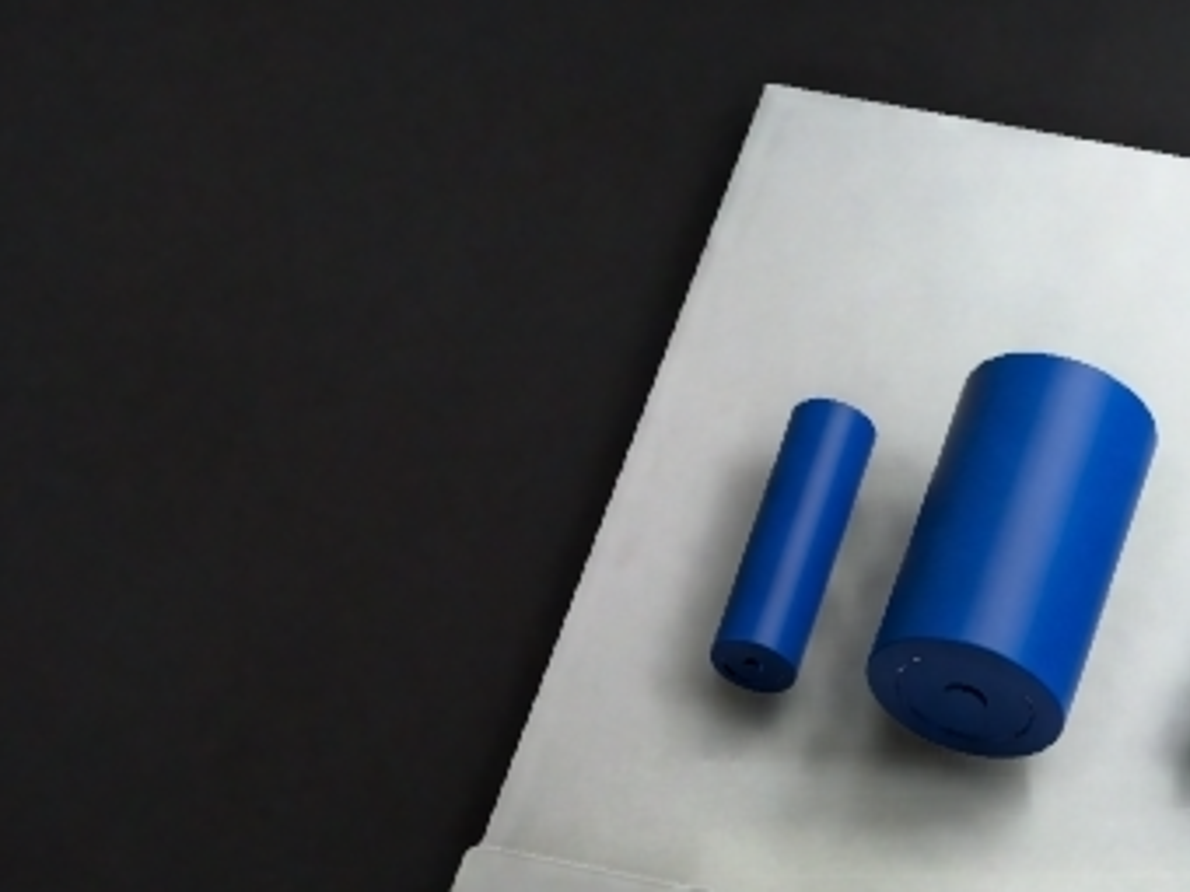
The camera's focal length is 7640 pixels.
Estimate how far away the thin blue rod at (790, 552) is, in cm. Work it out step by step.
Physical span ≈ 5.1 cm
Edge pixels: (745, 688), (841, 402)
Span in the image = √((841 - 745)² + (688 - 402)²) = 302 px
Depth = focal length × physical span / span in the image = 7640 × 5.1 / 302 = 129.0 cm
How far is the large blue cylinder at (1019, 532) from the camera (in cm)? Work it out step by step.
Physical span ≈ 6.6 cm
Edge pixels: (947, 748), (1077, 360)
Span in the image = √((1077 - 947)² + (748 - 360)²) = 409 px
Depth = focal length × physical span / span in the image = 7640 × 6.6 / 409 = 123.3 cm
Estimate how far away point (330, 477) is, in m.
1.28
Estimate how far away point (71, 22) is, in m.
1.34
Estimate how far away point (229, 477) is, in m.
1.28
